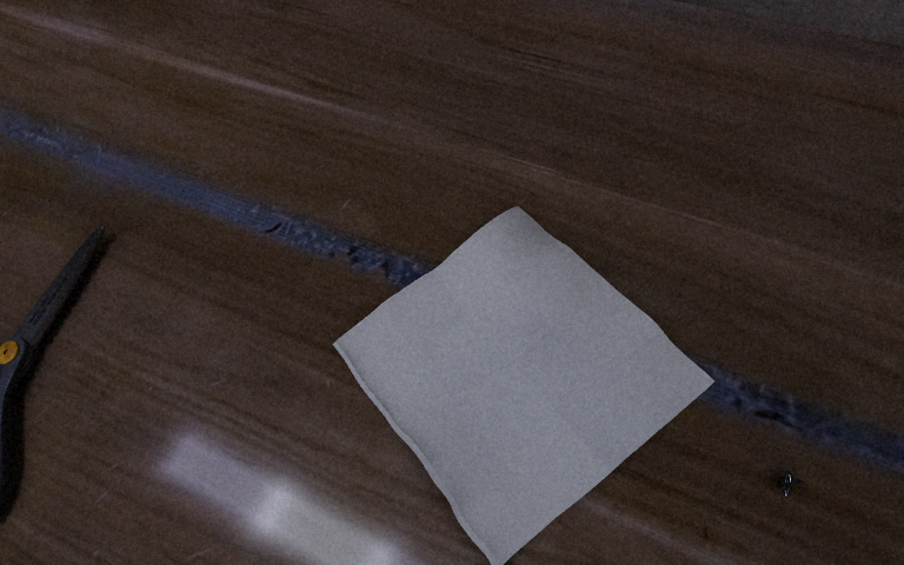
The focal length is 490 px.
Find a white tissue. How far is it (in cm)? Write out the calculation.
Pixel: (517, 374)
Edge pixels: (430, 270), (606, 476)
Apparent size = sqrt((606 - 430)^2 + (476 - 270)^2) = 271 px
Real size ≈ 14.6 cm
Distance from the camera = focal length * real size / apparent size = 490 * 14.6 / 271 = 26.4 cm
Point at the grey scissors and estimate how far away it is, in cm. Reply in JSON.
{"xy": [19, 359], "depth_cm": 29.6}
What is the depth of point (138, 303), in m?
0.315
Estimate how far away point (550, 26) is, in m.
0.364
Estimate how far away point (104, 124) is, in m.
0.377
